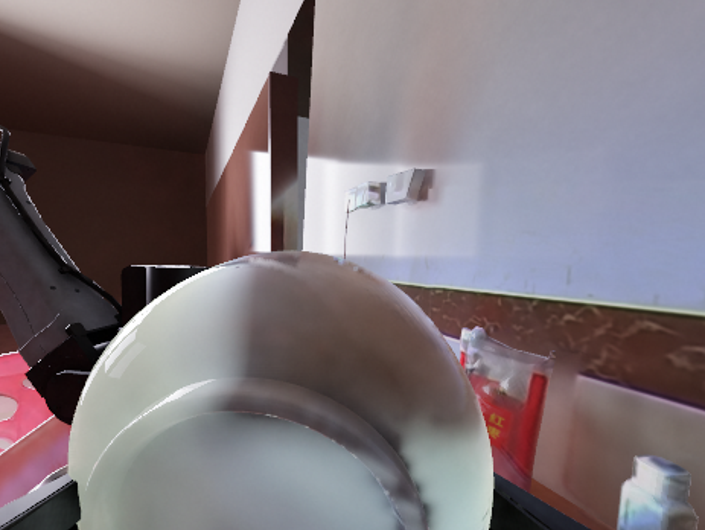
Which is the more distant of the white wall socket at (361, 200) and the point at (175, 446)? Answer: The white wall socket at (361, 200).
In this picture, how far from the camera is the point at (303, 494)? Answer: ~2.2 in.
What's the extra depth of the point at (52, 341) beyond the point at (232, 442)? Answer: ~6.1 in.
